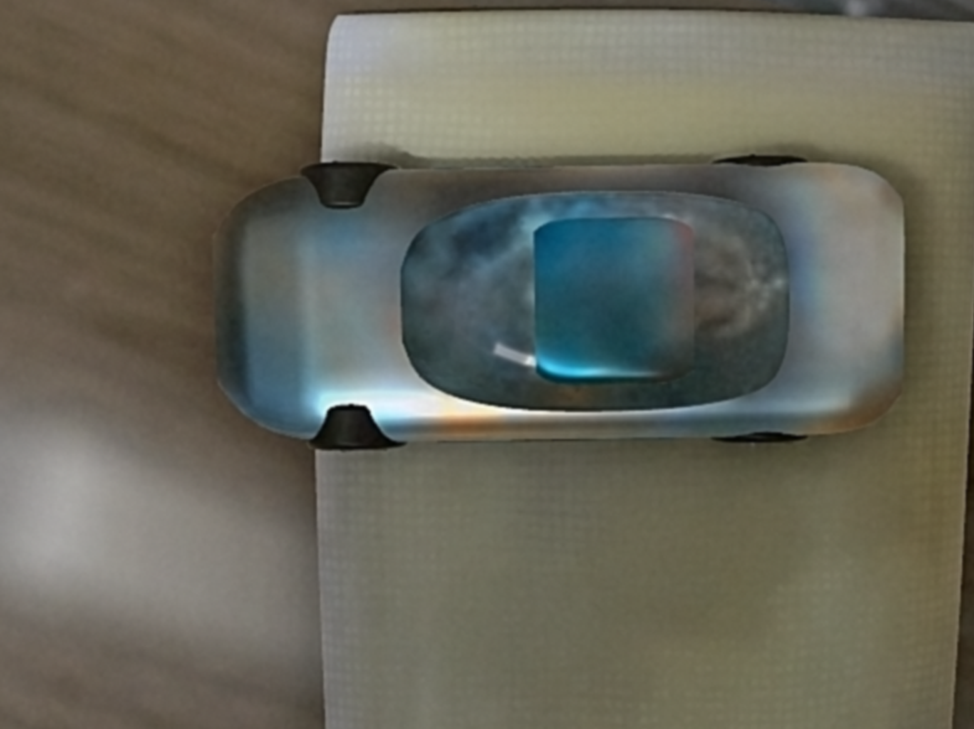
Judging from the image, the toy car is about 76 mm long.
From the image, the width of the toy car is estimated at 30 mm.
